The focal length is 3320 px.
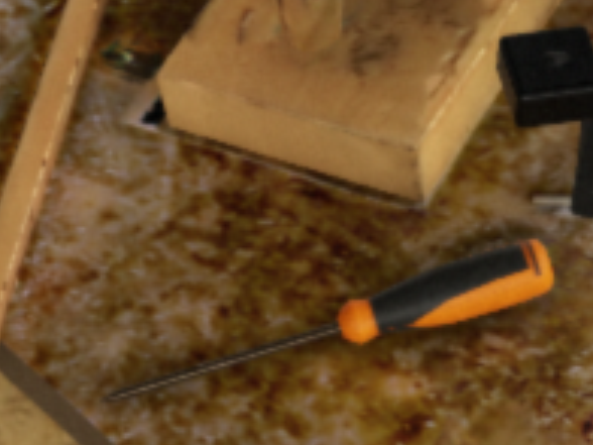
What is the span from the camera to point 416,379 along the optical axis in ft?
5.425

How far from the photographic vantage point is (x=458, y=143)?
174.1 centimetres

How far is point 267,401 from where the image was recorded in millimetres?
1659

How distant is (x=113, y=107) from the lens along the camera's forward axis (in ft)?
5.924

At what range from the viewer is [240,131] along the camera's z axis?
175.8cm

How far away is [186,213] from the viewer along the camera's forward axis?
68.82 inches

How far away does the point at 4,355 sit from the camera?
5.653ft

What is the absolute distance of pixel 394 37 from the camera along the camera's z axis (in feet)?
5.738

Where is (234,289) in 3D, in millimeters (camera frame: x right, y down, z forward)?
(-32, 34, 1709)

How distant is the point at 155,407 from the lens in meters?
1.667
